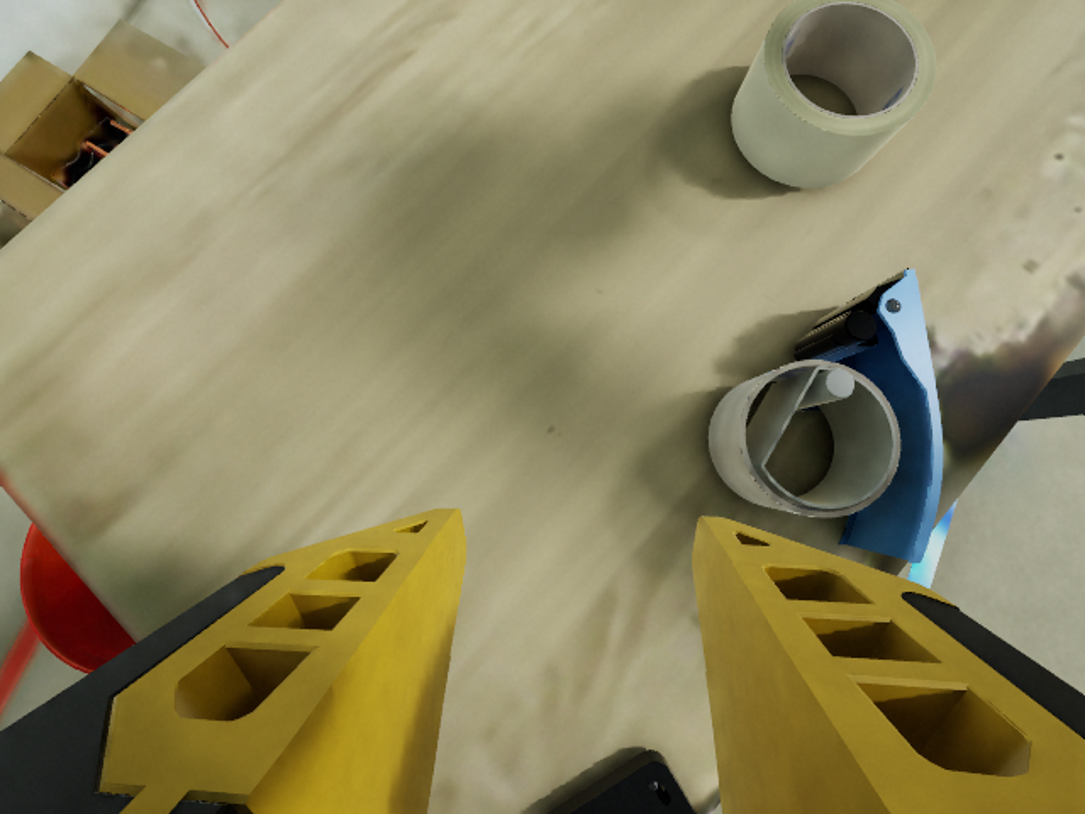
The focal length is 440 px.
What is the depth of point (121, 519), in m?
0.278
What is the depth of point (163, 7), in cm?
121.1
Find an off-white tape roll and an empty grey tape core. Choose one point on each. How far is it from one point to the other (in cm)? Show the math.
Off-white tape roll: pixel (895, 48), depth: about 27.1 cm
Empty grey tape core: pixel (731, 446), depth: about 24.1 cm
Offset in the image plane: about 27.0 cm
Depth offset = 27.1 - 24.1 = 3.0 cm
Total distance = sqrt(offset in the image plane^2 + depth offset^2) = sqrt(27.0^2 + 3.0^2) = 27.2 cm
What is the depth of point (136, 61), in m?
1.028
